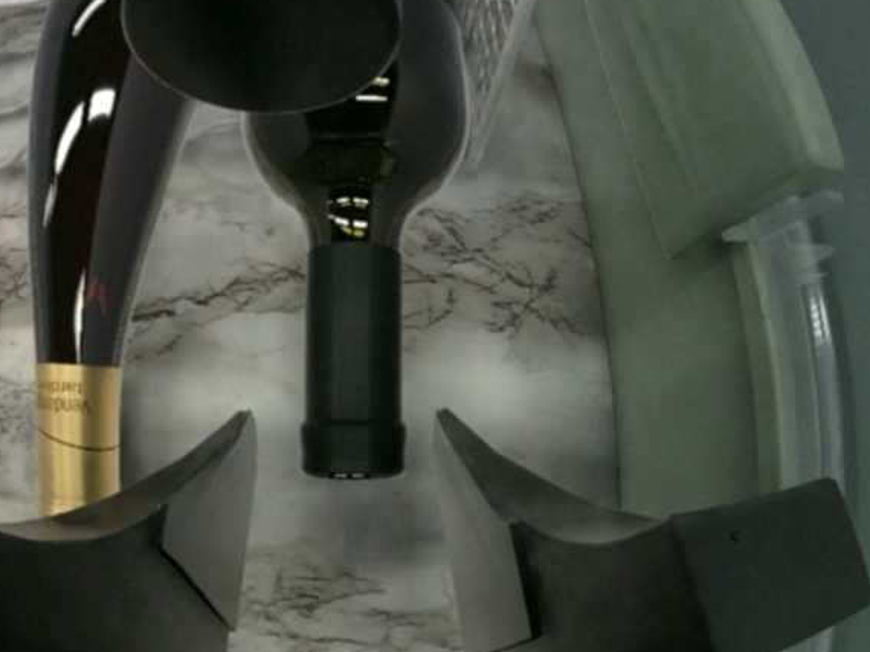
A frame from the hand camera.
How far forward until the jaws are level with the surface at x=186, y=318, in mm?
52 mm or so.

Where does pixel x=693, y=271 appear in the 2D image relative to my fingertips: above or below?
In the 2D image, pixel x=693, y=271 is above the fingertips.

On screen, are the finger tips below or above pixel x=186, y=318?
The finger tips appear below pixel x=186, y=318 in the picture.

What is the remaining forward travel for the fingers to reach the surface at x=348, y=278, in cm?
About 2.2 cm.

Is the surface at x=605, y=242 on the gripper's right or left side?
Confirmed: right.

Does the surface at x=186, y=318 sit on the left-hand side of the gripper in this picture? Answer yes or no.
Yes

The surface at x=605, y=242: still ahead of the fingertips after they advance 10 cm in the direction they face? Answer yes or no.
No

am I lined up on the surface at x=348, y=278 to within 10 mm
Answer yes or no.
No

